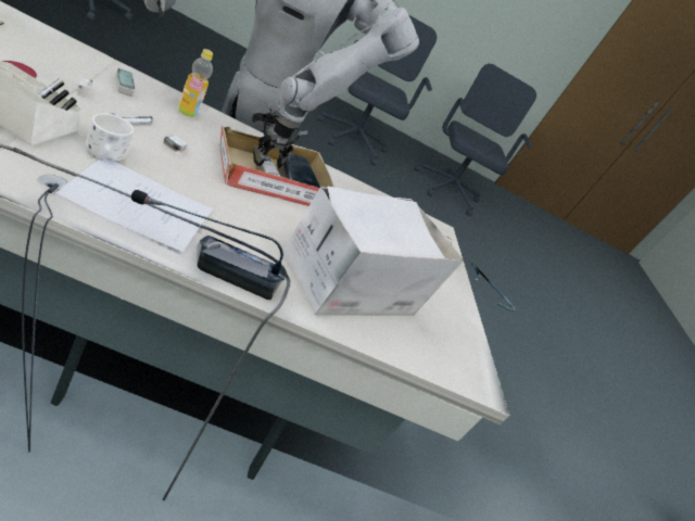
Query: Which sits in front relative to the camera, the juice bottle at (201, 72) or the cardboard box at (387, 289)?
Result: The cardboard box.
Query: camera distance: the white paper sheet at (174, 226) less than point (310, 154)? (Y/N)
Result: Y.
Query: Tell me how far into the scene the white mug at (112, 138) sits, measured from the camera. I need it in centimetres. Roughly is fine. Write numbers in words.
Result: One hundred thirty-four centimetres.
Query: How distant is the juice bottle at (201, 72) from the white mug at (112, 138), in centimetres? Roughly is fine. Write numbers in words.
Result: Forty-four centimetres.
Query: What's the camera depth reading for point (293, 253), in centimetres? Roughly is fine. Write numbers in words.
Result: One hundred forty centimetres.
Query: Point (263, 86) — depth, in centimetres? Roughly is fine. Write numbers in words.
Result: One hundred eighty-eight centimetres.
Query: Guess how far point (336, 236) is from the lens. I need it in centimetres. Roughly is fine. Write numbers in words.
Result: One hundred twenty-six centimetres.
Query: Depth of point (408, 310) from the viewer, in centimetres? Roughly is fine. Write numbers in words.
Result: One hundred forty-nine centimetres.
